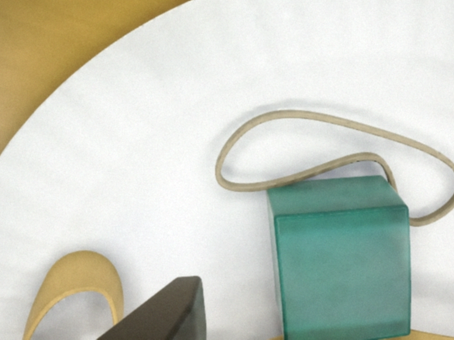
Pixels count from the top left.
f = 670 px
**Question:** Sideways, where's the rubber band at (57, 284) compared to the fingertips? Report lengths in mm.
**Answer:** 61 mm to the left.

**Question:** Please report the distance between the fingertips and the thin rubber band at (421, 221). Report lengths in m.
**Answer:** Approx. 0.071 m.

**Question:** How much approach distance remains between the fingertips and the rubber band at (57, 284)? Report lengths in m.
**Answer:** Approx. 0.047 m.

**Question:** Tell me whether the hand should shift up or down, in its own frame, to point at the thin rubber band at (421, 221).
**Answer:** Down.

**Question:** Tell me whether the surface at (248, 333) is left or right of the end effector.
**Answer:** Left.

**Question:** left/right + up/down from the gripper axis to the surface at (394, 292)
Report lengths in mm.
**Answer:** 20 mm to the right, then 21 mm down.

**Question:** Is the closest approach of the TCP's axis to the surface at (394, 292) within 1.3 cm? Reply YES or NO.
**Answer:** NO.

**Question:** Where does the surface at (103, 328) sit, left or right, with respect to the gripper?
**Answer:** Left.

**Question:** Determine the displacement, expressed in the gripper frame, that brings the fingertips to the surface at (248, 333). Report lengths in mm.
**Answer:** 15 mm to the left, then 47 mm down, then 64 mm forward.

